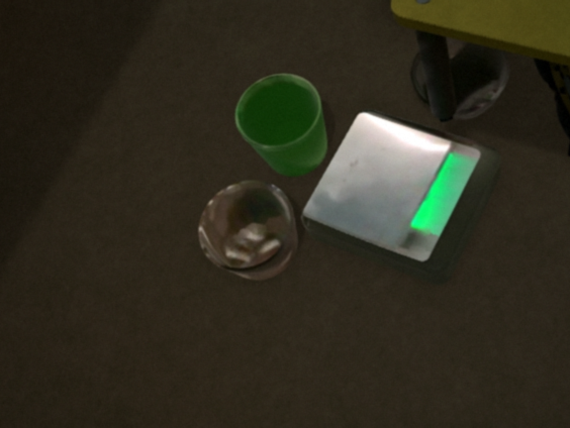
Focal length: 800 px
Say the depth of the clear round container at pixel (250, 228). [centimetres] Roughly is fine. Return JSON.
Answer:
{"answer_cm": 78}
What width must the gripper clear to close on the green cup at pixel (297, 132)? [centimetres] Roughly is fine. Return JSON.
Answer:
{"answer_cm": 10}
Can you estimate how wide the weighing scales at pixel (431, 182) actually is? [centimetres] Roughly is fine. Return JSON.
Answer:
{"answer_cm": 14}
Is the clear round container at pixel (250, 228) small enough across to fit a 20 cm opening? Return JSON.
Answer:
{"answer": true}
